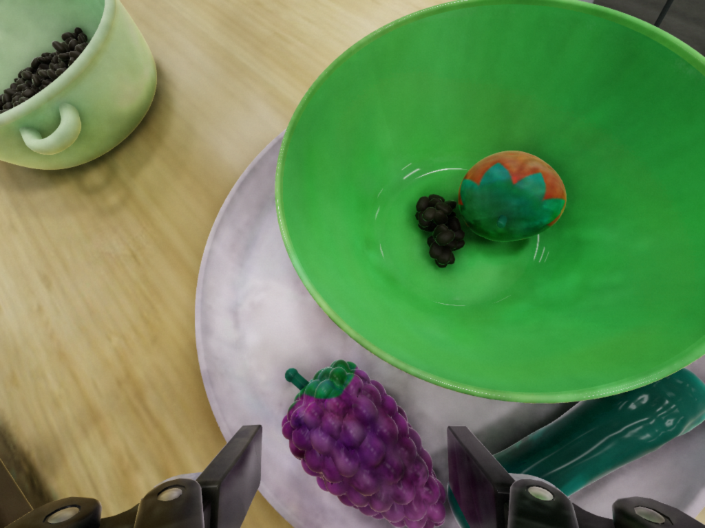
Find the depth of pixel (530, 147). A rough figure will do. 16 cm.
Estimate how far from the lens pixel (21, 438) is. A rough figure will do. 17 cm.
What is the distance between the camera and pixel (547, 412)? A rough figure will do. 13 cm.
How far into the scene is pixel (376, 115), counting from the camera? A rough figure will do. 15 cm.
Give me the depth of pixel (170, 16). A rough figure will do. 27 cm.
which is deeper pixel (295, 521) or pixel (450, 305) Pixel (450, 305).
